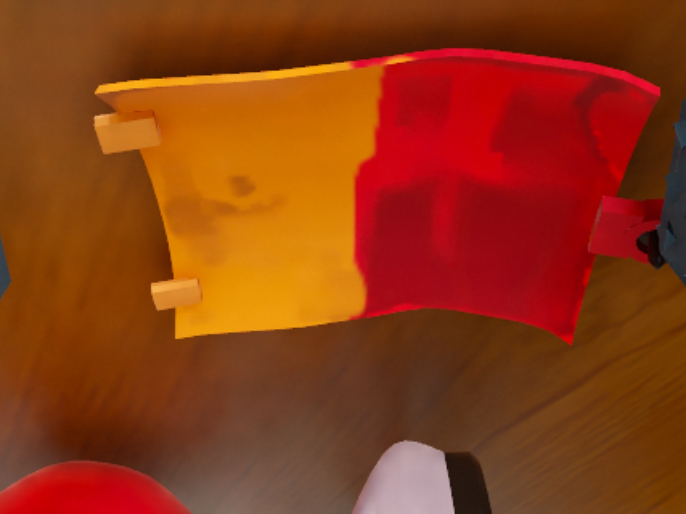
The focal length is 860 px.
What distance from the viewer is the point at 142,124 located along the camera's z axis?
0.10m

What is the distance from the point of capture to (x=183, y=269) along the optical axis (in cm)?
12.3

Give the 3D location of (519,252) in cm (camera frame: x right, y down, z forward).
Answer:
(2.5, -0.1, 12.2)

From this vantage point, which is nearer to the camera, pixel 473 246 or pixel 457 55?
pixel 457 55

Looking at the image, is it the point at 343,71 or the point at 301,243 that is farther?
the point at 301,243

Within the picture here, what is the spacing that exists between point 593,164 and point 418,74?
1.02 inches

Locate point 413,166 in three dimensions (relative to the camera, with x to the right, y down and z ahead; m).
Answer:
(0.009, -0.012, 0.112)

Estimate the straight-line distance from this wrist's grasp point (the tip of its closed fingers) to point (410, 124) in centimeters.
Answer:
1.7

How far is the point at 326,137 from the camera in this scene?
0.11 meters

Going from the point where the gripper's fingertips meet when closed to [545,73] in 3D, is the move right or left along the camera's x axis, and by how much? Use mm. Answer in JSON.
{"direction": "right", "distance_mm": 24}

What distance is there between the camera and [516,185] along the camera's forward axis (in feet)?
0.37

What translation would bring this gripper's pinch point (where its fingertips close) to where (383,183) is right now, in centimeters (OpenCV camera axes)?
(0.7, -0.2, 1.9)

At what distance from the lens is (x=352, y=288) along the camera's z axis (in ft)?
0.42

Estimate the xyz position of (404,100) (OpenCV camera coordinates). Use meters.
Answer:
(0.007, -0.018, 0.101)

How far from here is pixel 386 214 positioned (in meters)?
0.12

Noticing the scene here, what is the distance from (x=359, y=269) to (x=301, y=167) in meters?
0.02

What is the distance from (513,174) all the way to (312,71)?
0.109 feet

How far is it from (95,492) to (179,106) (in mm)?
85

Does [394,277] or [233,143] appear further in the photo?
[394,277]

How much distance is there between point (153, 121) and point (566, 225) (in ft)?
0.18

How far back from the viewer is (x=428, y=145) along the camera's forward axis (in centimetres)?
10.9

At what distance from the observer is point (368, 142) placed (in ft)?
0.35

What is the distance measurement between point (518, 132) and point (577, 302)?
0.101ft

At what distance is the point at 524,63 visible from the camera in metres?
0.09
